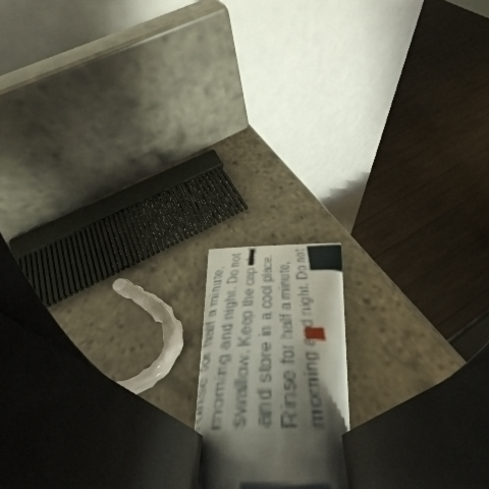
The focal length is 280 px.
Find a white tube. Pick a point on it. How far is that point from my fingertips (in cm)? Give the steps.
Where the fingertips would meet: at (267, 455), depth ≈ 8.4 cm
White tube: at (253, 314), depth ≈ 10.1 cm
Ahead = object depth - fingertip depth = 10.1 - 8.4 = 1.7 cm
Right of the fingertips ≈ -0.5 cm
Down from the fingertips ≈ -3.8 cm
Straight-line distance = √(ahead² + right² + down²) = √(1.7² + (-0.5)² + (-3.8)²) = 4.2 cm
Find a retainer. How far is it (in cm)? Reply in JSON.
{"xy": [121, 284], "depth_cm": 15.4}
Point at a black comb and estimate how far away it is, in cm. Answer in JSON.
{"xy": [74, 258], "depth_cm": 17.4}
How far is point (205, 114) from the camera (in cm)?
19.2
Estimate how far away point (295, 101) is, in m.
0.250
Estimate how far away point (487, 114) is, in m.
1.377
